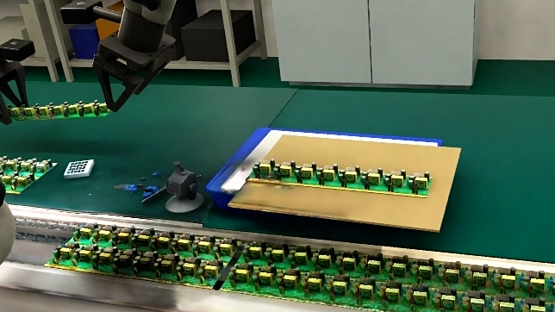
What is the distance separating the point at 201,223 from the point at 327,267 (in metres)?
0.199

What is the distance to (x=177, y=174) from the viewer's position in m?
0.919

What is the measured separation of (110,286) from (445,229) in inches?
16.67

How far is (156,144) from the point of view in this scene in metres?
1.130

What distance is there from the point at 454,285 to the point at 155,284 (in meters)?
0.358

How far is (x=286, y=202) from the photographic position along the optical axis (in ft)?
2.697

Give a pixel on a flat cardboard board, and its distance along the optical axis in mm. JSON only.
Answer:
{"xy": [375, 209], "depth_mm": 785}

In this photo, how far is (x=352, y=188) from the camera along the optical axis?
833mm

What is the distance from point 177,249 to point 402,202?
302 millimetres

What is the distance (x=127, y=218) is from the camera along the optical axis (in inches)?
36.68

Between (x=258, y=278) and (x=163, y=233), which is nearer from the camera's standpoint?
(x=258, y=278)

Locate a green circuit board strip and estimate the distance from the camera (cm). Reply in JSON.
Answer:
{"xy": [34, 113], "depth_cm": 110.3}

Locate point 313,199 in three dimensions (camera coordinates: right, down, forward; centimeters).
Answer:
(4.6, 5.5, 82.2)

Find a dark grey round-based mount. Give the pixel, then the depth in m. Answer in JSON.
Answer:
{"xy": [184, 193], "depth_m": 0.913}

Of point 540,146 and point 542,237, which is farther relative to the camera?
point 540,146

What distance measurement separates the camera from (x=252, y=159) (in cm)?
94.7

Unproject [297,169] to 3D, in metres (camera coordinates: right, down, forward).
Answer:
(0.027, 0.018, 0.871)

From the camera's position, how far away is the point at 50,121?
127.9 cm

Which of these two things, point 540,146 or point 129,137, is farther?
point 129,137

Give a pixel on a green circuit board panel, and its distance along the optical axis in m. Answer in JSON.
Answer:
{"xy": [201, 262], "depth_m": 0.825}

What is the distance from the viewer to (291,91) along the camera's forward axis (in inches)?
50.29
